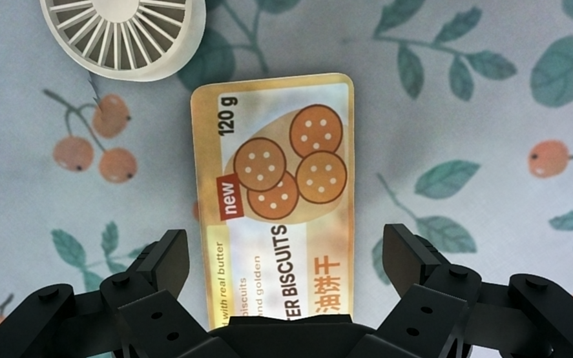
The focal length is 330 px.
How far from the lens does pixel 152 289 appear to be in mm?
95

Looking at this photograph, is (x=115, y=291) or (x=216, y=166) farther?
(x=216, y=166)

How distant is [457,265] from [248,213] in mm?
90

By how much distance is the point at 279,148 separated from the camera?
152 mm

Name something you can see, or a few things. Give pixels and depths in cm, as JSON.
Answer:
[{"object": "yellow biscuit package", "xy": [291, 229], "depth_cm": 16.1}]

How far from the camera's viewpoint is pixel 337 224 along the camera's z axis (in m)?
0.163

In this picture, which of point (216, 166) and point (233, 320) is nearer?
point (233, 320)

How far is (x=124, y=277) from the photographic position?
0.323 feet

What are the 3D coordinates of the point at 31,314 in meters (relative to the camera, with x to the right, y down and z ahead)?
(-0.067, 0.035, 0.084)

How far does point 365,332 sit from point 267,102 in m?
0.102

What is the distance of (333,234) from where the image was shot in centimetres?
16.5

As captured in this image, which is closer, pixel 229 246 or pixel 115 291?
pixel 115 291

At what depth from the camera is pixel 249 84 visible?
149 millimetres

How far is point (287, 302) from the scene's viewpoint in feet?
0.566

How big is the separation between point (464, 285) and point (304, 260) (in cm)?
8.2

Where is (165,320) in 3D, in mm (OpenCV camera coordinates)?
(-27, 32, 74)

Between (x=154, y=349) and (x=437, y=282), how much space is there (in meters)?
0.076

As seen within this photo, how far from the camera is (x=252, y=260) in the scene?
0.543 feet
